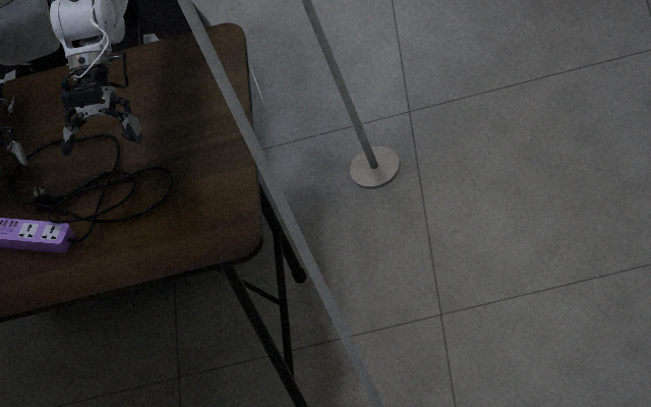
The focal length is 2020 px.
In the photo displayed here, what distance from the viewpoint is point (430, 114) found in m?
4.745

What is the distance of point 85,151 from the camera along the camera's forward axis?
154.84 inches

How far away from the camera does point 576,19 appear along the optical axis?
480.1 centimetres

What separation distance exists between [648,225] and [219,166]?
1069mm

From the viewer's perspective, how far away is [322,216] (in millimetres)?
4646

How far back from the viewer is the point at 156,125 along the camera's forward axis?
12.869 ft

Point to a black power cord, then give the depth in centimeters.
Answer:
(89, 218), 376.0 centimeters

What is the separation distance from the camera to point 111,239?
377.4 cm

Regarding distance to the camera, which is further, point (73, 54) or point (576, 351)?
point (576, 351)

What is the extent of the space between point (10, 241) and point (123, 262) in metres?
0.235

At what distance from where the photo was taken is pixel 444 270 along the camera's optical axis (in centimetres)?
445.6

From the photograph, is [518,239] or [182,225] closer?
[182,225]

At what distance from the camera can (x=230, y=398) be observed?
14.447 feet

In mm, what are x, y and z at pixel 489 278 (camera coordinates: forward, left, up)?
(4408, -358, -163)

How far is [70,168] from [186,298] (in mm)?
770

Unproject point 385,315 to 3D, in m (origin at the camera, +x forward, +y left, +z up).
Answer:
(4.424, -0.130, -0.246)

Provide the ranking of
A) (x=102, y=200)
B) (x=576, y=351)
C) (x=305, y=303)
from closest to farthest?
(x=102, y=200) < (x=576, y=351) < (x=305, y=303)

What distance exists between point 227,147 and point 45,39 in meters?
0.522
